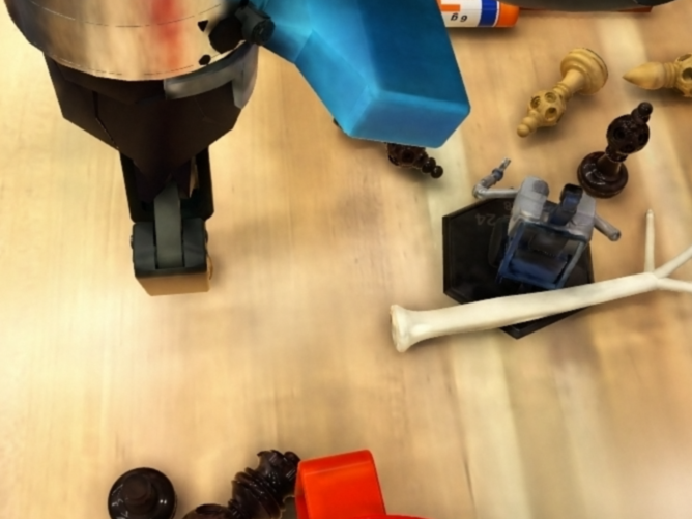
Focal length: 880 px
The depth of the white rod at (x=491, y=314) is forty-four centimetres.
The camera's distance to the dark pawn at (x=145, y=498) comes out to thirty-seven centimetres.
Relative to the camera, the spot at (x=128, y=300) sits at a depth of forty-five centimetres.
